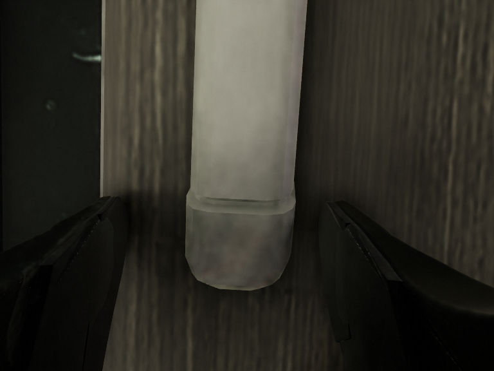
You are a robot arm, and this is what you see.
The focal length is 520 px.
so is pixel (334,2) left of the tool tip or what
(Y/N)
Answer:
N
so is pixel (325,37) left of the tool tip or what
(Y/N)
Answer:
N
Would moving the gripper 30 mm in its pointing direction leave it still before pixel (325,37)? (Y/N)
Answer:
Y
Determine if the end effector, advanced 80 mm along its pointing direction, would still be short of pixel (334,2). (Y/N)
Answer:
N
How far to the side of the end effector does pixel (210,92) lie?
Answer:
left: 4 mm
